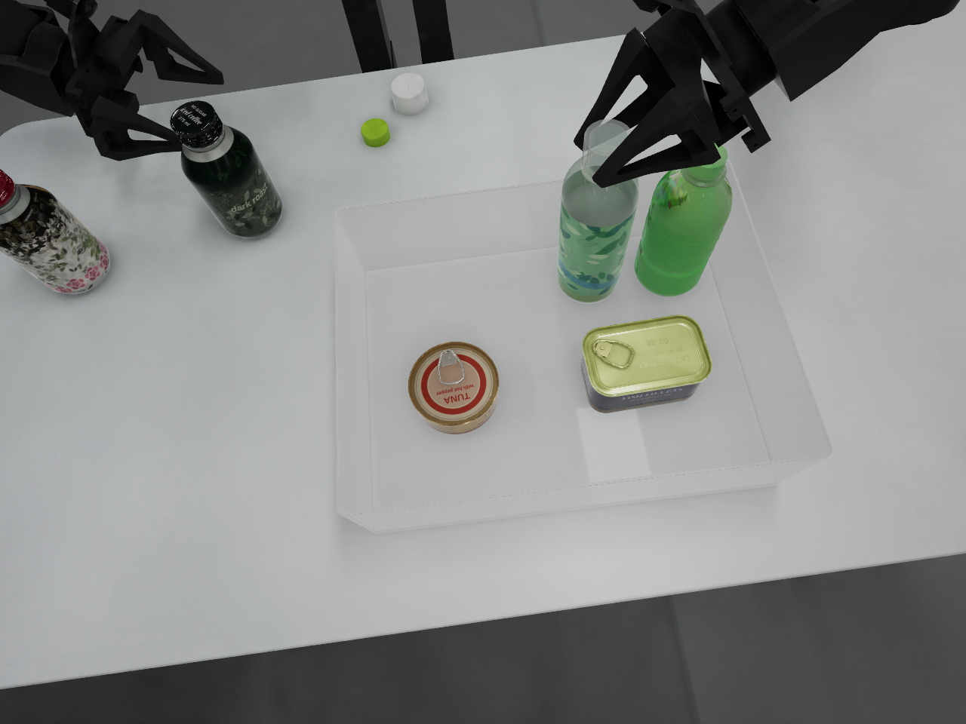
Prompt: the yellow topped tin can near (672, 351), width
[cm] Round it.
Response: around 7 cm

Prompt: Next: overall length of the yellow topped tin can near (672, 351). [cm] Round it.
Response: around 10 cm

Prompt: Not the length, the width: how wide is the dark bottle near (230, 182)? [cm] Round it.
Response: around 6 cm

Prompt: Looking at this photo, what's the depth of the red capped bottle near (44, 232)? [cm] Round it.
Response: around 54 cm

